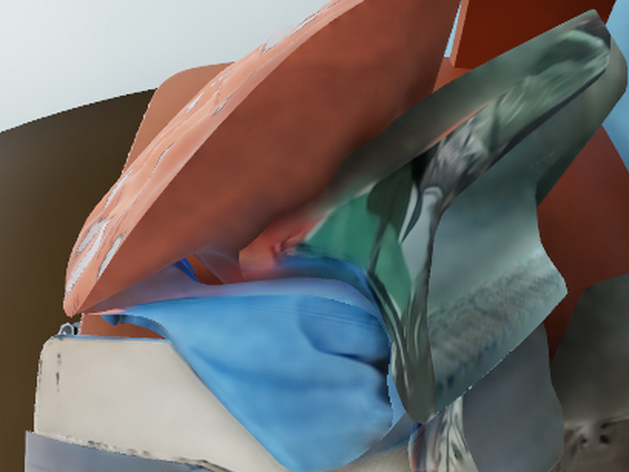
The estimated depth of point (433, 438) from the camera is 9.7 centimetres.
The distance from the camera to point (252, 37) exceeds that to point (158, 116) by 100.9 centimetres.
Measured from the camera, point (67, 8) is 104.1 centimetres away.
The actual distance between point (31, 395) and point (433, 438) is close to 125.1 centimetres.
